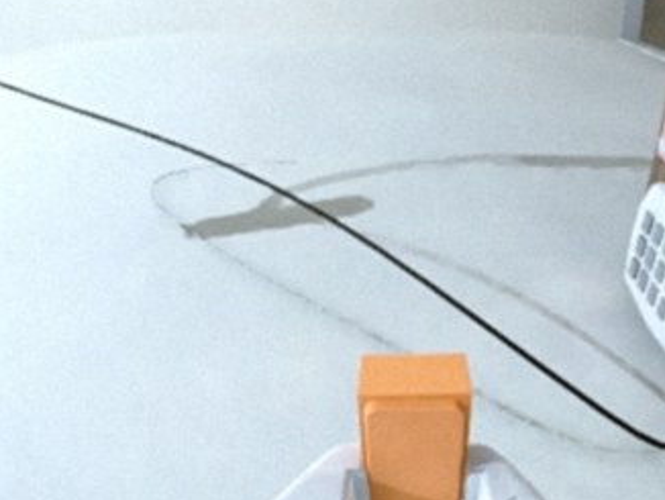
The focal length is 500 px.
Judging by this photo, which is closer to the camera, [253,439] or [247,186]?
[253,439]

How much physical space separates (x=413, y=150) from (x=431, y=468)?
52.4 cm

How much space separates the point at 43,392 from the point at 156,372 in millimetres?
78

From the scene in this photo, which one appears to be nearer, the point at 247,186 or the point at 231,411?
the point at 231,411

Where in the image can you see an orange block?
(421, 407)

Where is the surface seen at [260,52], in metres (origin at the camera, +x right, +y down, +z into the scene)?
(-0.179, -0.456, 1.091)

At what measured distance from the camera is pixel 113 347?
30.8 centimetres

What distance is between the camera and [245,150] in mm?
580

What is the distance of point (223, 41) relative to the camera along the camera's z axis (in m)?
1.241

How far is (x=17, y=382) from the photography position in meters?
0.277

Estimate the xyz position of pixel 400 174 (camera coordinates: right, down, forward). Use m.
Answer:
(0.071, -0.079, 0.510)

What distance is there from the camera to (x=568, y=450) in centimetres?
22.7

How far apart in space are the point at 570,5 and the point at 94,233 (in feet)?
4.961

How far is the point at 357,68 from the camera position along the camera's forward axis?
3.015ft

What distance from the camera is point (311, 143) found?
590 millimetres

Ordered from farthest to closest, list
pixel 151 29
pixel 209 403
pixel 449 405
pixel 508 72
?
pixel 151 29 → pixel 508 72 → pixel 209 403 → pixel 449 405

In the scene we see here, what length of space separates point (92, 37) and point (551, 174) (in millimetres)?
1579

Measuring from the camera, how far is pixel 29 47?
4.892 feet
